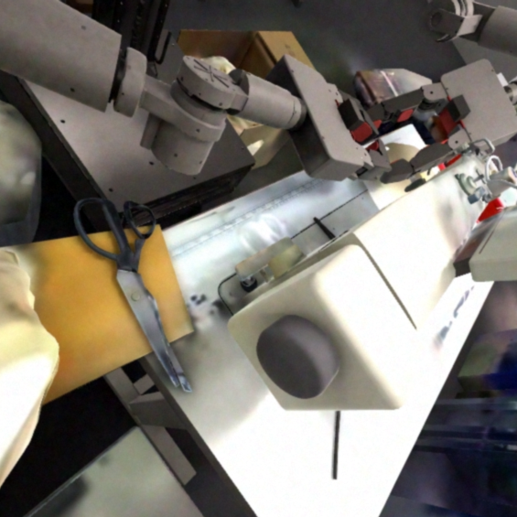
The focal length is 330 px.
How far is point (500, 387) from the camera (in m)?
1.852
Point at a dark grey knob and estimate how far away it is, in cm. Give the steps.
Location: (283, 357)
Edge pixels: (268, 326), (327, 385)
Size in pixels = sqrt((327 - 268)^2 + (385 - 326)^2) = 83 px
Physical size: about 6.8 cm
Depth = focal length * physical size / size in pixels = 330 * 6.8 / 83 = 27.0 cm
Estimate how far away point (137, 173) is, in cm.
84.9
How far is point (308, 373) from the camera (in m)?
0.263
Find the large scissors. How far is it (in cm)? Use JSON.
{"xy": [138, 306], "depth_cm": 40.0}
